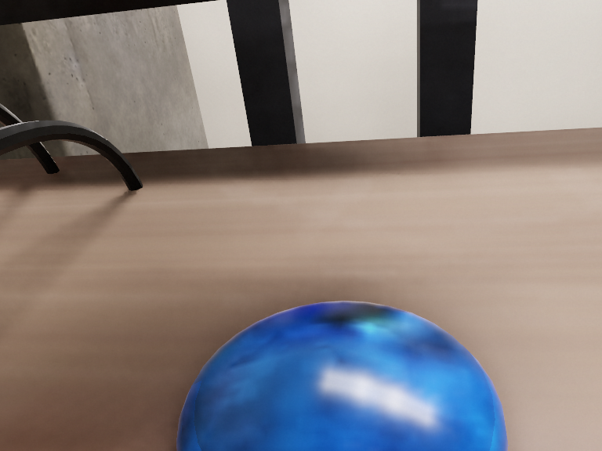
Question: Can you tell how far the point at x=166, y=371 is from the camera (centimetres)? Roughly is fine. Digits only.
Answer: 14

Question: Which is nearest the camera out of the point at x=248, y=394 and the point at x=119, y=395?
Answer: point at x=248, y=394

Question: Which would the camera see as farther away: the point at x=131, y=353 or the point at x=97, y=164?
Answer: point at x=97, y=164

Question: At what distance from the camera does the point at x=525, y=369 appear (centimetres)? Roughly is fine. Digits only.
Answer: 13

Question: Depth to the point at x=257, y=397, please. Answer in centimetres. Roughly is fine. Digits only.
Answer: 9

